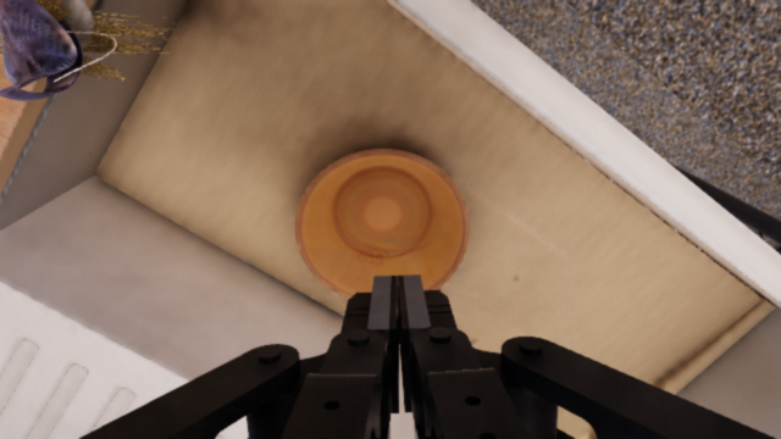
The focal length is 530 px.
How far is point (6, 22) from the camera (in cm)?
10.5
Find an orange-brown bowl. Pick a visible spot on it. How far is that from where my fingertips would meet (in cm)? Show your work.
Where the fingertips would meet: pixel (398, 315), depth ≈ 15.3 cm
Orange-brown bowl: pixel (378, 216), depth ≈ 26.8 cm
Ahead = object depth - fingertip depth = 26.8 - 15.3 = 11.5 cm
Right of the fingertips ≈ -0.8 cm
Down from the fingertips ≈ -2.9 cm
Distance = √(ahead² + right² + down²) = √(11.5² + (-0.8)² + (-2.9)²) = 11.9 cm
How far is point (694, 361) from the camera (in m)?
0.295
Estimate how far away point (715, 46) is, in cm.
66.6
